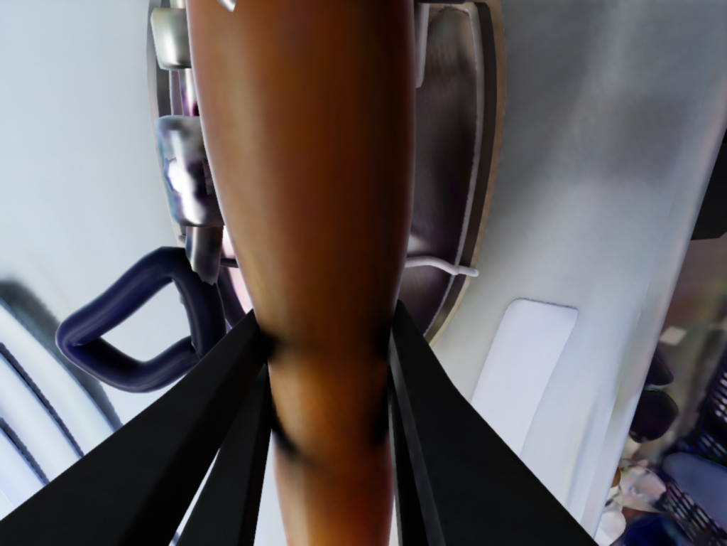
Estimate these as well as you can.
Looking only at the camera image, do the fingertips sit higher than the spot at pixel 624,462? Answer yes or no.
yes
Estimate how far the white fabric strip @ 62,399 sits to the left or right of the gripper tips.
left: 19.1 cm
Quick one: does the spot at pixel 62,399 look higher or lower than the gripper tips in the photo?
lower
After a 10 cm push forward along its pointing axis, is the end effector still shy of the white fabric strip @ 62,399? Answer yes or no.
no
